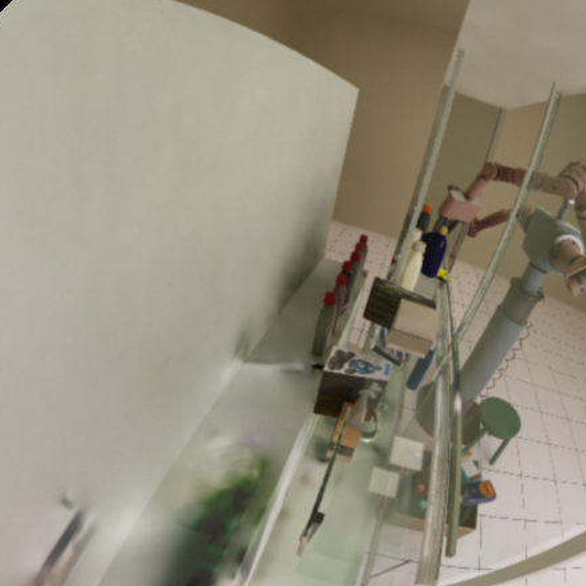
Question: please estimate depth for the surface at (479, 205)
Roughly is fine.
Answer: It's about 93 centimetres away.

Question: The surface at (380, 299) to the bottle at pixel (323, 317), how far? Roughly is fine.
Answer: Best guess: 26 centimetres.

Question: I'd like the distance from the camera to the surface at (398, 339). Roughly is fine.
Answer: It's roughly 77 centimetres from the lens.

